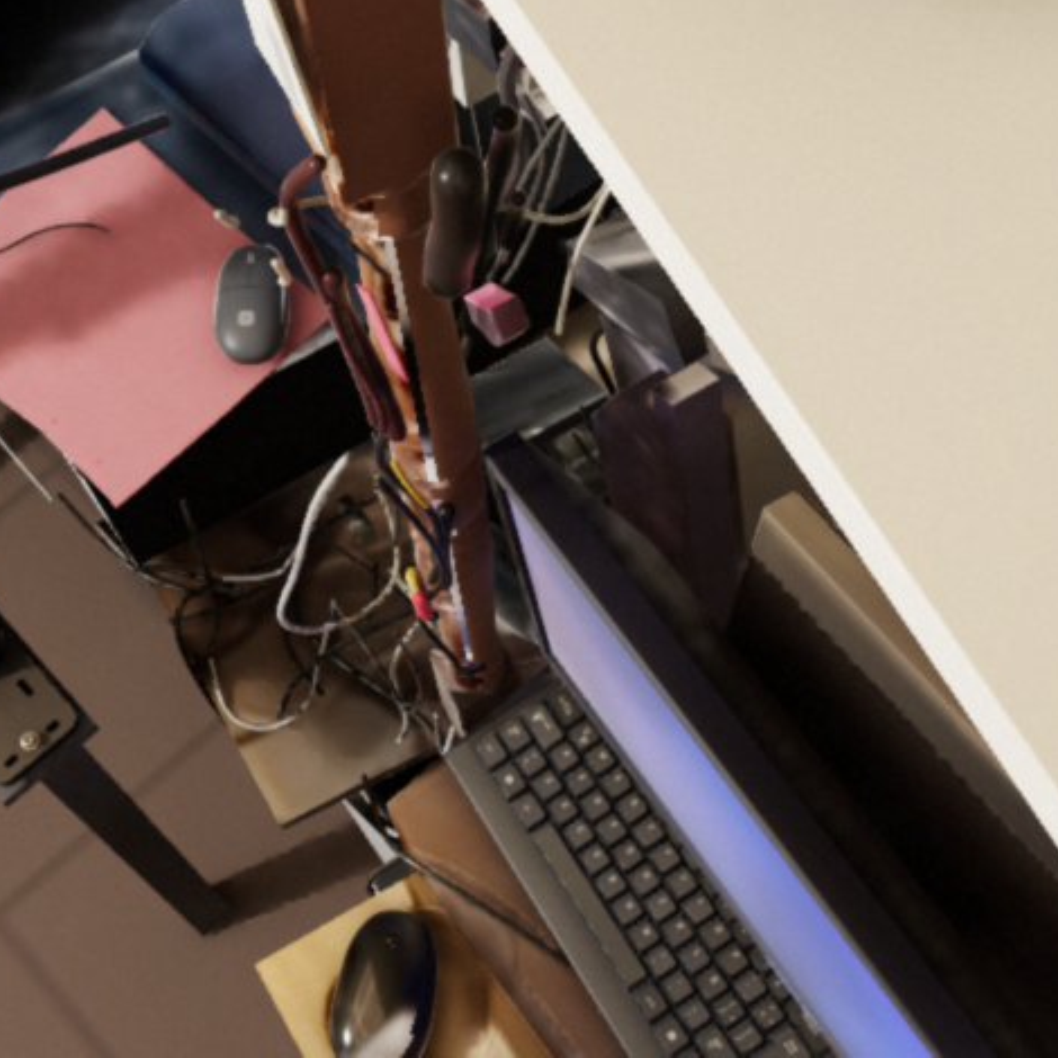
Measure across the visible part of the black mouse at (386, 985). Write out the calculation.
True size ≈ 6.5 cm
Edges: (338, 980), (436, 991)
Size in the image = sqrt((436 - 338)^2 + (991 - 980)^2) = 99 px
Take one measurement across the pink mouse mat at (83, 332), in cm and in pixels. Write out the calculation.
True size ≈ 21.6 cm
Edges: (16, 411), (201, 198)
Size in the image = sqrt((201 - 16)^2 + (411 - 198)^2) = 282 px
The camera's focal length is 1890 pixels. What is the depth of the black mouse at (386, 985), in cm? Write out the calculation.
Depth = focal length * true size / size in the image = 1890 * 6.5 / 99 = 124.1 cm
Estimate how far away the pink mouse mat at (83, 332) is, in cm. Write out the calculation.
Depth = focal length * true size / size in the image = 1890 * 21.6 / 282 = 144.8 cm
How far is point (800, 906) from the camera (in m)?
0.95
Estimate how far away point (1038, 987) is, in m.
1.02
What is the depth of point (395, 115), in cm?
69.0
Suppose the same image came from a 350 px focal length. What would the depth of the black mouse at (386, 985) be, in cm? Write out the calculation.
Depth = focal length * true size / size in the image = 350 * 6.5 / 99 = 23.0 cm
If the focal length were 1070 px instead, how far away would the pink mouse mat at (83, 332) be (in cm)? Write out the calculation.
Depth = focal length * true size / size in the image = 1070 * 21.6 / 282 = 82.0 cm
